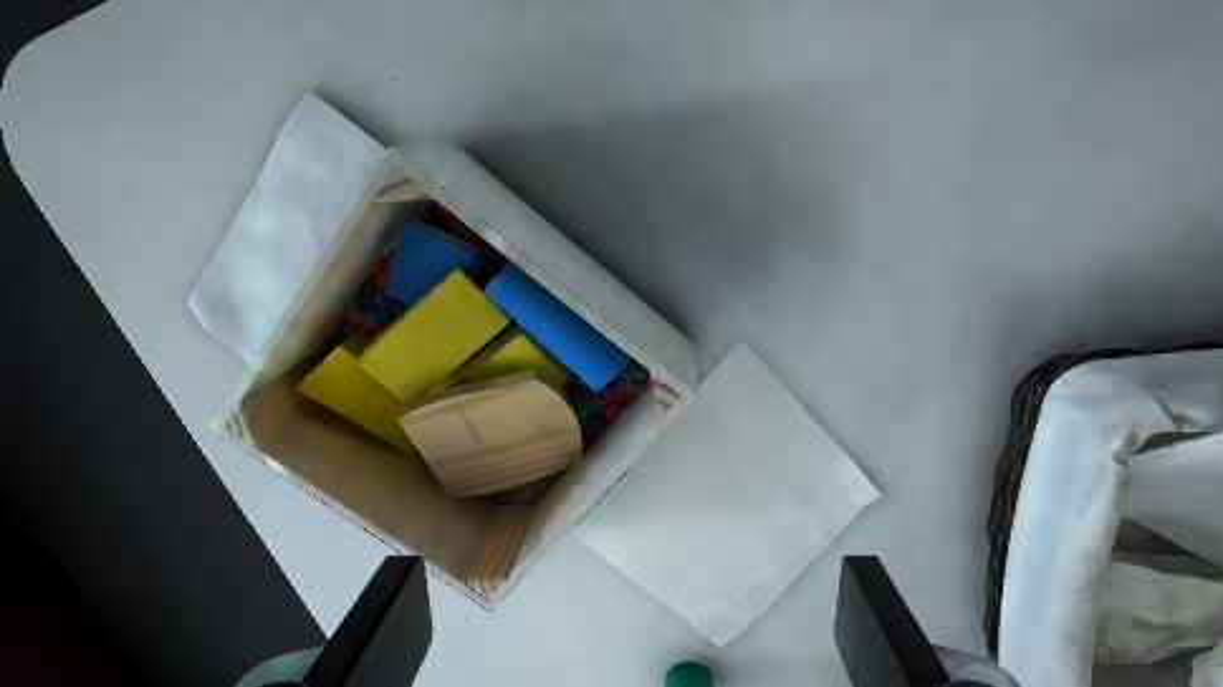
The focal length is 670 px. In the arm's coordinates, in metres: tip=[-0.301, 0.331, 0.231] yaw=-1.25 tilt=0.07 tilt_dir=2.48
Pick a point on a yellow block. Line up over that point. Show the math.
Yellow block: pixel (418, 357)
Where the gripper would land: (660, 360)
Error right in the image ≈ -0.098 m
Error up in the image ≈ 0.005 m
Image right, in the arm's axes = (cos(yaw), sin(yaw)) = (cos(-1.25), sin(-1.25)) = (0.315, -0.949)
Image up, in the arm's axes = (-sin(yaw), cos(yaw)) = (0.949, 0.315)
Move = error right * image right + error up * image up = -0.098 * (0.315, -0.949) + 0.005 * (0.949, 0.315) = (-0.026, 0.095) m
Target = tip + move = (-0.301, 0.331) + (-0.026, 0.095) = (-0.327, 0.426) m
Length of the move = sqrt((-0.026)^2 + 0.095^2) = 0.098 m
Lined up before the move (within 0.02 m)? 0.098 >= 0.02, so no
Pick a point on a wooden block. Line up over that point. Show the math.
Wooden block: pixel (486, 423)
Where the gripper would land: (660, 360)
Error right in the image ≈ -0.073 m
Error up in the image ≈ -0.023 m
Image right, in the arm's axes = (cos(yaw), sin(yaw)) = (cos(-1.25), sin(-1.25)) = (0.315, -0.949)
Image up, in the arm's axes = (-sin(yaw), cos(yaw)) = (0.949, 0.315)
Move = error right * image right + error up * image up = -0.073 * (0.315, -0.949) + (-0.023) * (0.949, 0.315) = (-0.045, 0.062) m
Target = tip + move = (-0.301, 0.331) + (-0.045, 0.062) = (-0.346, 0.393) m
Length of the move = sqrt((-0.045)^2 + 0.062^2) = 0.077 m
Lined up before the move (within 0.02 m)? 0.077 >= 0.02, so no
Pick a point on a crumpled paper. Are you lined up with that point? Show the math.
Crumpled paper: pixel (1153, 622)
Where the gripper would land: (660, 360)
Error right in the image ≈ 0.219 m
Error up in the image ≈ -0.110 m
Image right, in the arm's axes = (cos(yaw), sin(yaw)) = (cos(-1.25), sin(-1.25)) = (0.315, -0.949)
Image up, in the arm's axes = (-sin(yaw), cos(yaw)) = (0.949, 0.315)
Move = error right * image right + error up * image up = 0.219 * (0.315, -0.949) + (-0.110) * (0.949, 0.315) = (-0.035, -0.242) m
Target = tip + move = (-0.301, 0.331) + (-0.035, -0.242) = (-0.336, 0.089) m
Length of the move = sqrt((-0.035)^2 + (-0.242)^2) = 0.245 m
Lined up (within 0.02 m)? 0.245 >= 0.02, so no
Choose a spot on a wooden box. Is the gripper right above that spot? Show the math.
Wooden box: pixel (481, 534)
Where the gripper would land: (660, 360)
Error right in the image ≈ -0.082 m
Error up in the image ≈ -0.081 m
Image right, in the arm's axes = (cos(yaw), sin(yaw)) = (cos(-1.25), sin(-1.25)) = (0.315, -0.949)
Image up, in the arm's axes = (-sin(yaw), cos(yaw)) = (0.949, 0.315)
Move = error right * image right + error up * image up = -0.082 * (0.315, -0.949) + (-0.081) * (0.949, 0.315) = (-0.103, 0.052) m
Target = tip + move = (-0.301, 0.331) + (-0.103, 0.052) = (-0.404, 0.383) m
Length of the move = sqrt((-0.103)^2 + 0.052^2) = 0.115 m
Lined up (within 0.02 m)? 0.115 >= 0.02, so no
